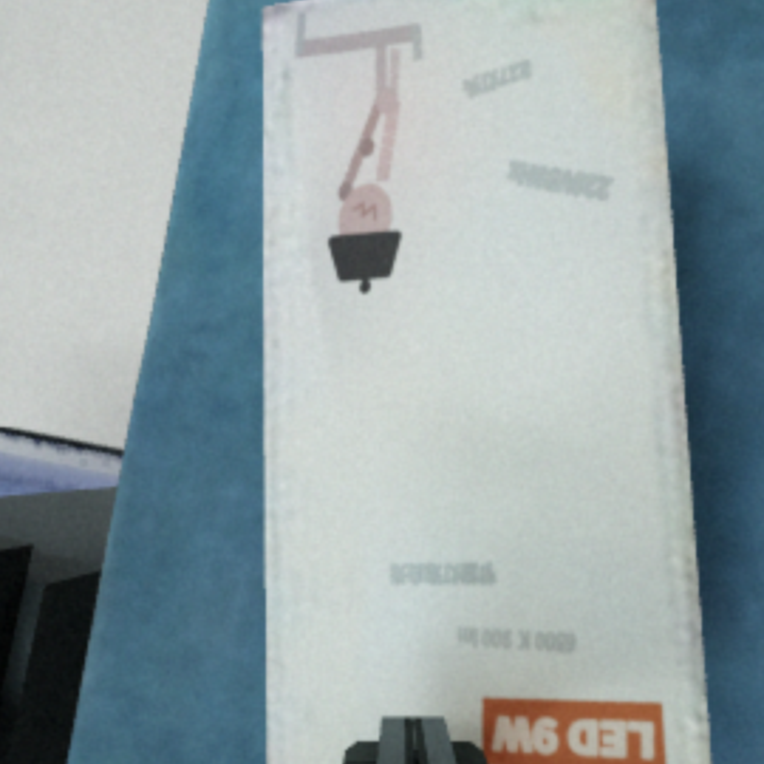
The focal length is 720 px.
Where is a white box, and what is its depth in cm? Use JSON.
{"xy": [397, 581], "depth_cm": 17.5}
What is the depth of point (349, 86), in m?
0.19
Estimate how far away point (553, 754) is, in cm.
16.2
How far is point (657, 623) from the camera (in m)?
0.16
